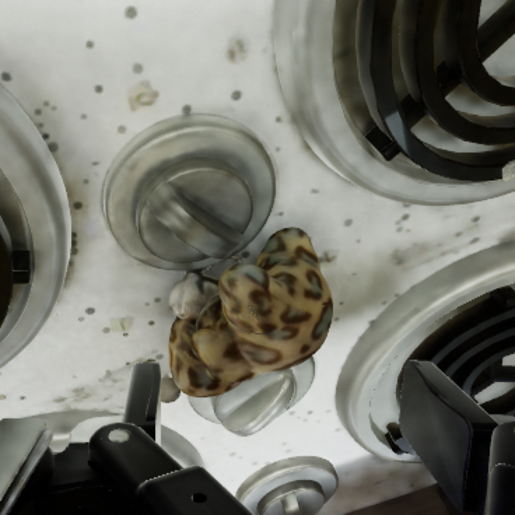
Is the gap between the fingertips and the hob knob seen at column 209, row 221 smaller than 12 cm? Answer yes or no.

Yes

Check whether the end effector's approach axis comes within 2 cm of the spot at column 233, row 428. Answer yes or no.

No

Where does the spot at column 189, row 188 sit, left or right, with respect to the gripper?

left

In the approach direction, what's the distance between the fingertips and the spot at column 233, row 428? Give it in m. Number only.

0.051

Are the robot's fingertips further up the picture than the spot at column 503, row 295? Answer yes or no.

No

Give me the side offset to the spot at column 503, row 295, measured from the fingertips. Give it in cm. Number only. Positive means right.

9.3

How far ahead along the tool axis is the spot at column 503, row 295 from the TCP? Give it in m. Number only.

0.053

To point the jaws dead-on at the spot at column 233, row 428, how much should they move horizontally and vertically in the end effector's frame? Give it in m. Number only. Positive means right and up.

[-0.007, -0.045]

